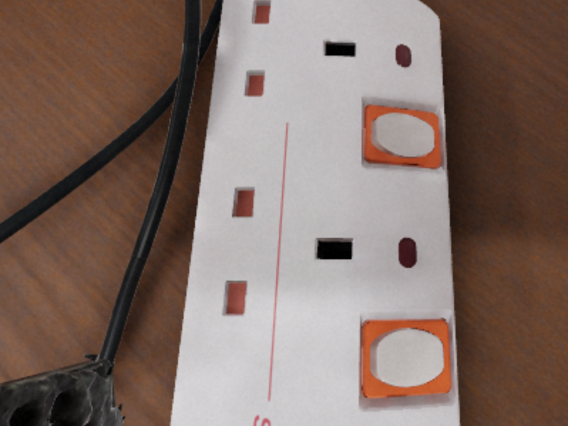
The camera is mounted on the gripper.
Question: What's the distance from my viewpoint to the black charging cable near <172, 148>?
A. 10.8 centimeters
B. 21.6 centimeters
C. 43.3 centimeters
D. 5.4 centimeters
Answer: A.

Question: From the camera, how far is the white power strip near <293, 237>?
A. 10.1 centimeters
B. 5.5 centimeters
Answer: A.

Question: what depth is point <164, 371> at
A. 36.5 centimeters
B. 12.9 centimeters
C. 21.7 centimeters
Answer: B.

